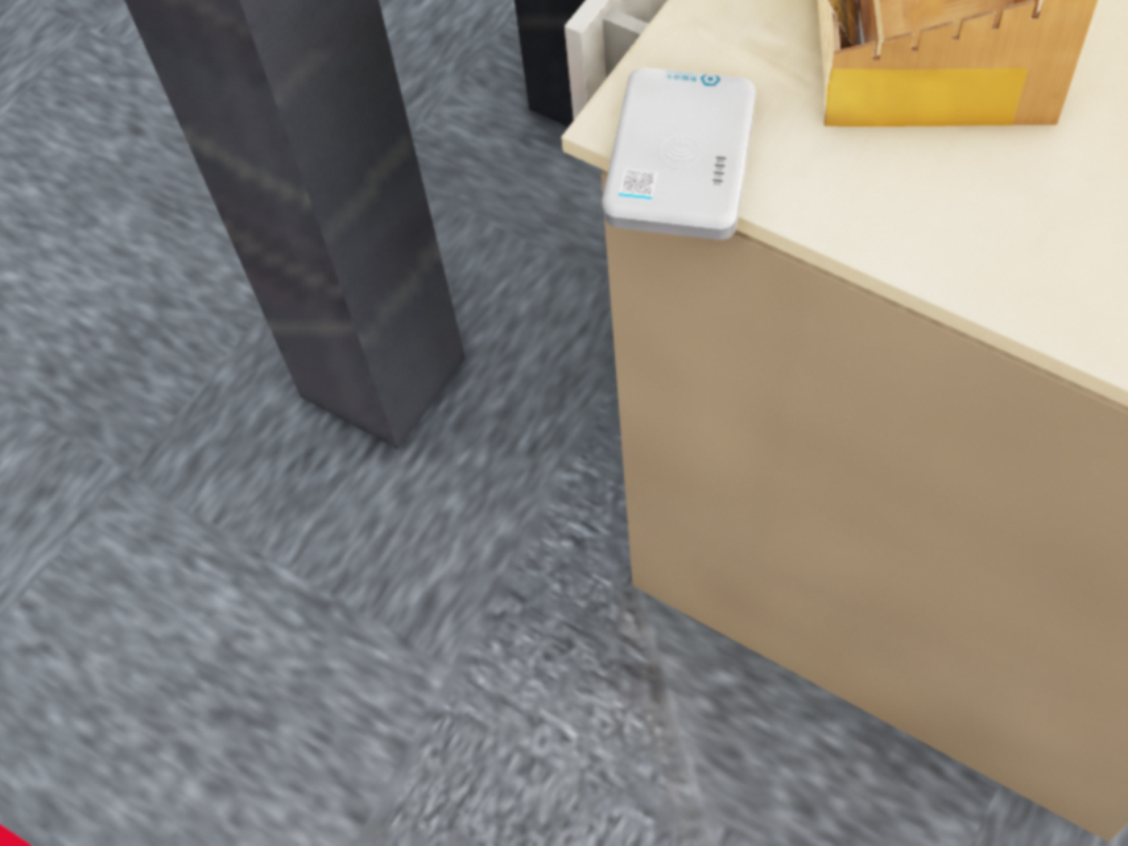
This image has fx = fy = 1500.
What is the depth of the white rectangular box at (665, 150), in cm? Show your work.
Physical size ≈ 8.7 cm
Edge pixels: (613, 142), (746, 163)
Apparent size = sqrt((746 - 613)^2 + (163 - 142)^2) = 135 px
Distance from the camera = focal length * physical size / apparent size = 1500 * 8.7 / 135 = 96.7 cm
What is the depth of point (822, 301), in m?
0.994
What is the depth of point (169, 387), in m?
1.779
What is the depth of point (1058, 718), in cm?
131.3
